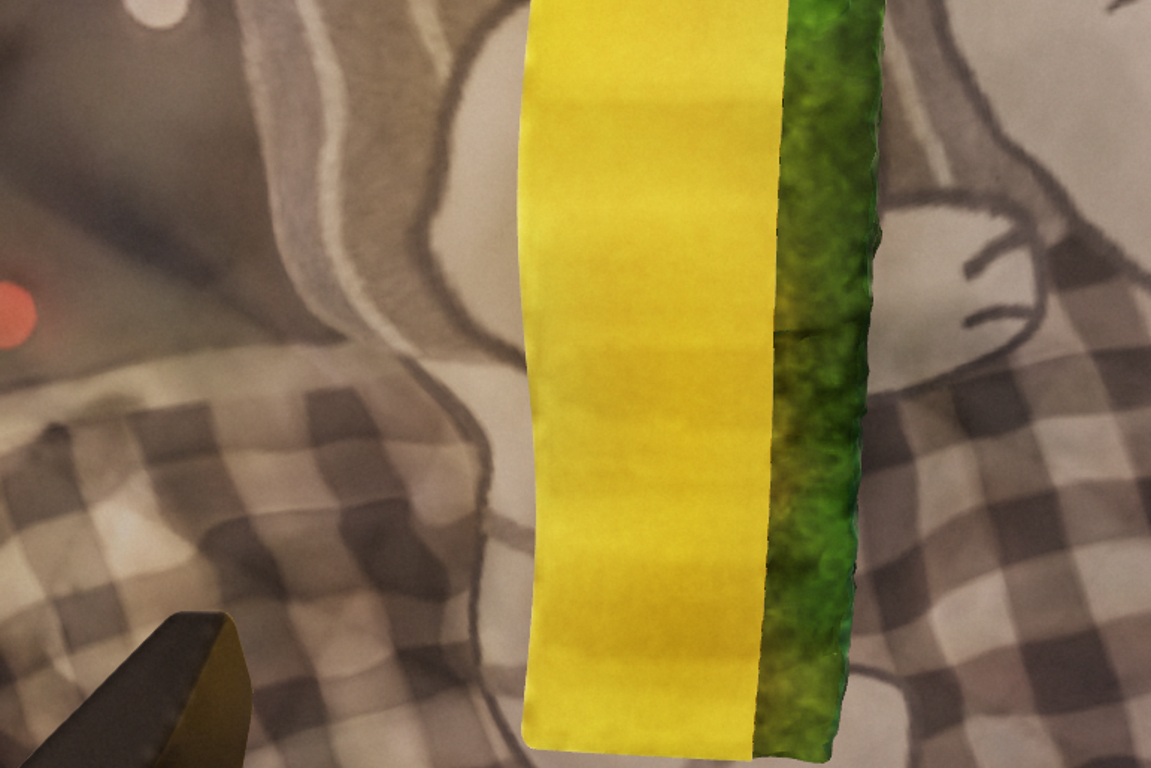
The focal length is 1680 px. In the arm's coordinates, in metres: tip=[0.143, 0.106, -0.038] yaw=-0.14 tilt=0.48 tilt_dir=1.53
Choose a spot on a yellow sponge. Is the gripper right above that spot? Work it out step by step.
Yellow sponge: at (757, 17)
Going straight down, the gripper lands at: (767, 549)
Error right in the picture ≈ -0.001 m
Error up in the picture ≈ 0.047 m
Picture right, in the arm's axes = (cos(yaw), sin(yaw)) = (cos(-0.14), sin(-0.14)) = (0.990, -0.140)
Picture up, in the arm's axes = (-sin(yaw), cos(yaw)) = (0.140, 0.990)
Move = error right × picture right + error up × picture up = -0.001 × (0.990, -0.140) + 0.047 × (0.140, 0.990) = (0.006, 0.047) m
New position = tip + move = (0.143, 0.106) + (0.006, 0.047) = (0.149, 0.153) m
Length of the move = √(0.006² + 0.047²) = 0.047 m
Lined up (within 0.02 m)? 0.047 ≥ 0.02, so no
